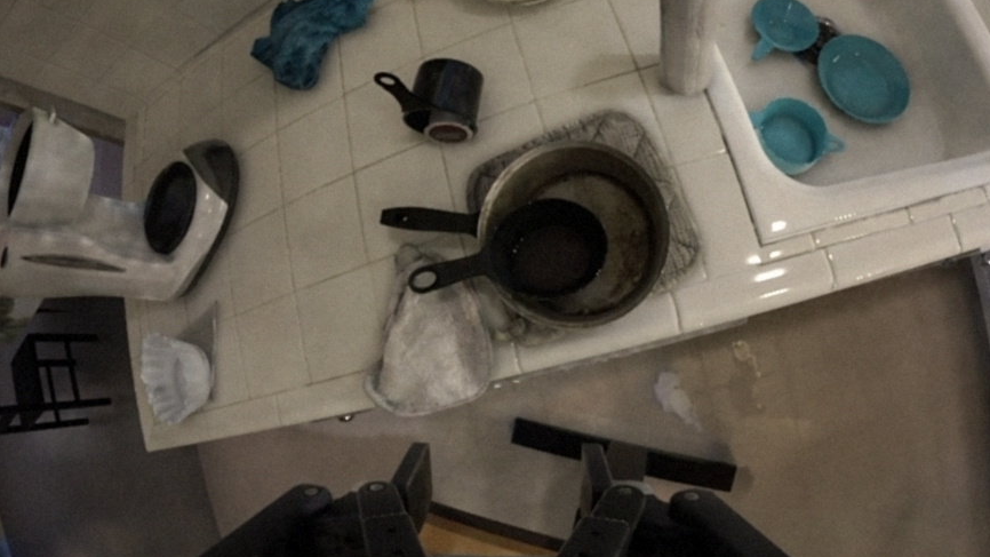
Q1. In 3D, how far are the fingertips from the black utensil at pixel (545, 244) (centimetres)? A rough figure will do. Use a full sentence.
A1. Right now, the black utensil at pixel (545, 244) is 31 cm from the gripper tips.

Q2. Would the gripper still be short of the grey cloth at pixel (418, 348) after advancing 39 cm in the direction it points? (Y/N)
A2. N

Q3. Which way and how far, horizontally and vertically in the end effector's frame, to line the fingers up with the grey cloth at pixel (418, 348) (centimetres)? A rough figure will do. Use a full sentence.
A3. To line the gripper up with the grey cloth at pixel (418, 348) in its own frame, it should move 10 cm to the left and 2 cm down.

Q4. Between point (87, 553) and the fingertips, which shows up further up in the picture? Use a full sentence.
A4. The fingertips are further up in the picture.

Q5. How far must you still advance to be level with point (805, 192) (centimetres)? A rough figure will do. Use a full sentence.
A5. Looking down the gripper's axis, the fingertips are behind point (805, 192) by 26 cm.

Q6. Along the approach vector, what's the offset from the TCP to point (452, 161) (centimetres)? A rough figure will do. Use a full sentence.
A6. Only counting the approach direction, point (452, 161) is forward of the fingertip plane by 36 cm.

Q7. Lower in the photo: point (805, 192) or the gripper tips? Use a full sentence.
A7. The gripper tips are lower in the photo.

